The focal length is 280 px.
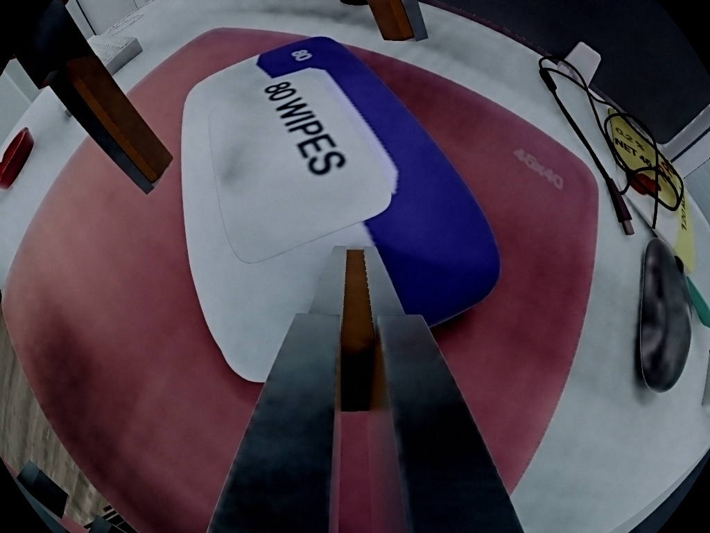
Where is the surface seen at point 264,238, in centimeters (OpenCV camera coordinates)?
(-2.9, -0.9, 8.6)

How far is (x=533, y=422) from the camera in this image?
0.359 ft

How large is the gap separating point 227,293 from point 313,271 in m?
0.03

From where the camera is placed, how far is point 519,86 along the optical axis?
0.19 metres

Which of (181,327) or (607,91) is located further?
(607,91)

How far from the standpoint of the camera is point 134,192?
144 millimetres

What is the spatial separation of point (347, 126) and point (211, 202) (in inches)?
2.40

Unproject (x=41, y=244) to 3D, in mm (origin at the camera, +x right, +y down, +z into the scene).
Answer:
(-278, -19, 130)

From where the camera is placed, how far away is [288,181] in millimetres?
91

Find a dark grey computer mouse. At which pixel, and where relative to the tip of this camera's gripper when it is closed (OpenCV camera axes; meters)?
[656,342], offset (0.204, 0.049, 0.017)

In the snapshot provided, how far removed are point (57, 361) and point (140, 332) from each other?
0.10 m

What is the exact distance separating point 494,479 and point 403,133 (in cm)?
11.5

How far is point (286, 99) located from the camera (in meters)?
0.11

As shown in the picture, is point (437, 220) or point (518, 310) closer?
point (437, 220)

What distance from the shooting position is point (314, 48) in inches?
5.39

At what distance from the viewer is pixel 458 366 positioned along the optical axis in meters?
0.12

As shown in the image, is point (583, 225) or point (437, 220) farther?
point (583, 225)

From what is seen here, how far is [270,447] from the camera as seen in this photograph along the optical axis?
17 millimetres
